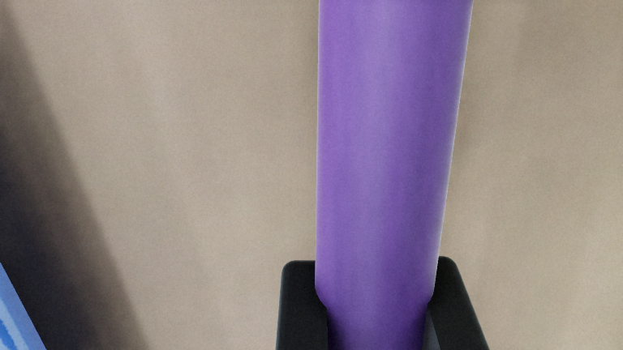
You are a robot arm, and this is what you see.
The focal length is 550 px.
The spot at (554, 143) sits 4 inches from the camera.
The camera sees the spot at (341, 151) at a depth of 2 inches.
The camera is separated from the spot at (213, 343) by 5 inches.
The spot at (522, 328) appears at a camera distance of 5 inches.
